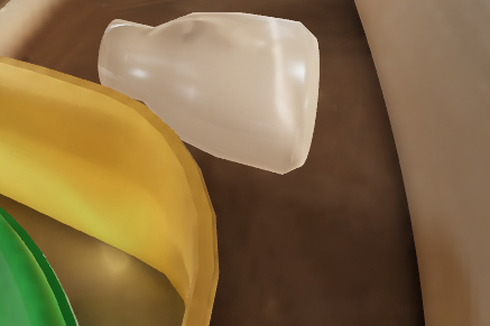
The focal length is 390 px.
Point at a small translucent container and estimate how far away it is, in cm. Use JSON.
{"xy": [188, 77], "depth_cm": 11.3}
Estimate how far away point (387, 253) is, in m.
0.129
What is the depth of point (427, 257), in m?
0.115
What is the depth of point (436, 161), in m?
0.116
